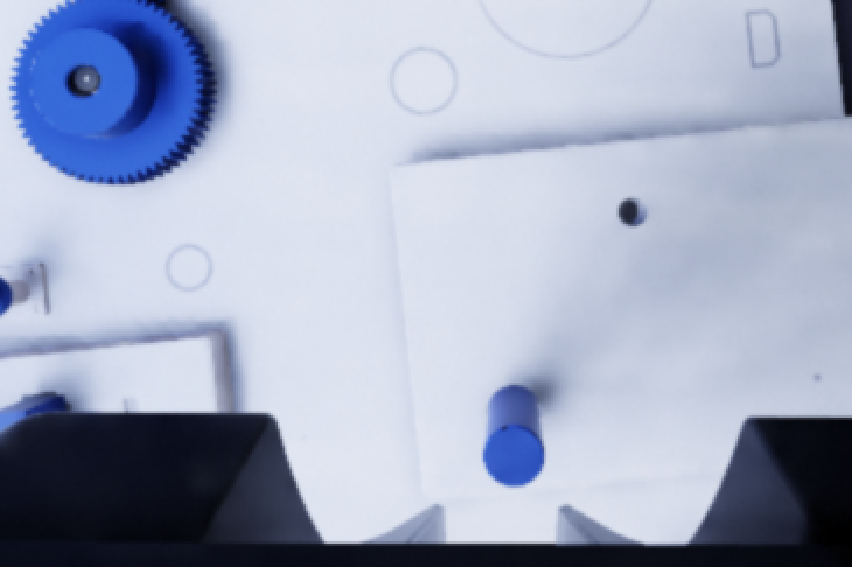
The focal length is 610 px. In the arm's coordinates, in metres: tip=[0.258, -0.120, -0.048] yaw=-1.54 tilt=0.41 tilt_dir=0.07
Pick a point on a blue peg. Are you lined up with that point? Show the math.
Blue peg: pixel (512, 442)
Spot straight below the gripper: (503, 444)
Offset right in the picture ≈ 0.002 m
Offset up in the picture ≈ 0.014 m
Picture right, in the arm's axes = (cos(yaw), sin(yaw)) = (cos(-1.54), sin(-1.54)) = (0.031, -1.000)
Picture up, in the arm's axes = (-sin(yaw), cos(yaw)) = (1.000, 0.031)
Move = offset right × picture right + offset up × picture up = 0.002 × (0.031, -1.000) + 0.014 × (1.000, 0.031) = (0.014, -0.002) m
New position = tip + move = (0.258, -0.120) + (0.014, -0.002) = (0.272, -0.122) m
Length of the move = √(0.014² + (-0.002)²) = 0.014 m
Lined up (within 0.02 m)? 0.014 < 0.02, so yes
